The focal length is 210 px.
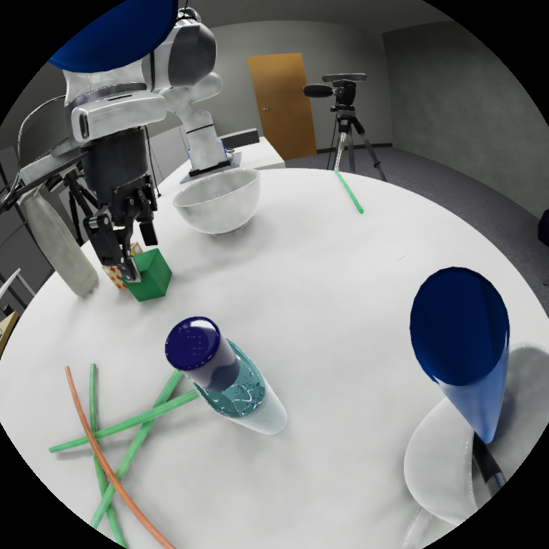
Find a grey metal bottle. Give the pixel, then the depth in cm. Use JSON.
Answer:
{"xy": [73, 262], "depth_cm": 27.1}

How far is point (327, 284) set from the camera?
9.10 inches

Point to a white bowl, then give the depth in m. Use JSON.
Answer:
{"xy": [226, 197], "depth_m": 0.272}

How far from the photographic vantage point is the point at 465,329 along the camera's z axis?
1.5 cm

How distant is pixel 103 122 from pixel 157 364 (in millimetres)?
222

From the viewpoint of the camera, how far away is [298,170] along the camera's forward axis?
0.56m

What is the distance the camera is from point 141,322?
0.776ft

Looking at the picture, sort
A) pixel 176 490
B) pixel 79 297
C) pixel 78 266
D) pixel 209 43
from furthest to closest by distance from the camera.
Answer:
1. pixel 79 297
2. pixel 78 266
3. pixel 209 43
4. pixel 176 490

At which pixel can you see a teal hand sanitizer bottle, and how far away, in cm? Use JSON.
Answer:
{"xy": [251, 412], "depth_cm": 7.5}

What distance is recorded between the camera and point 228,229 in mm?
326

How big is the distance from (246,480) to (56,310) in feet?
1.68

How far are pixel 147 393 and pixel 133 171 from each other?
22.0 centimetres

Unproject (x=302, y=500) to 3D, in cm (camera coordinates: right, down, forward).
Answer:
(1.9, 15.4, 8.7)

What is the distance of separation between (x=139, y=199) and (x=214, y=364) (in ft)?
0.77

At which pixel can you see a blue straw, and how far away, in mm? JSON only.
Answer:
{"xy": [445, 332], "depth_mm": 16}

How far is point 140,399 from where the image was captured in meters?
0.16

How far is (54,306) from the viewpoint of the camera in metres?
0.32

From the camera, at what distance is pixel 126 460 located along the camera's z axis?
10.1 centimetres

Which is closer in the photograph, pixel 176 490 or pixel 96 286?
pixel 176 490

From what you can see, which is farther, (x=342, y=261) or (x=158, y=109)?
(x=342, y=261)

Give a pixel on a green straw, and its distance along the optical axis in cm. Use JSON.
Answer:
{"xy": [92, 417], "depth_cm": 13.4}

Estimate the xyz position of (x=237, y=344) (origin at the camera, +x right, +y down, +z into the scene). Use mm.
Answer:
(-35, 67, 196)

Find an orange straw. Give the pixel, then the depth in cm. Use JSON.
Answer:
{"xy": [76, 401], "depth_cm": 13.0}
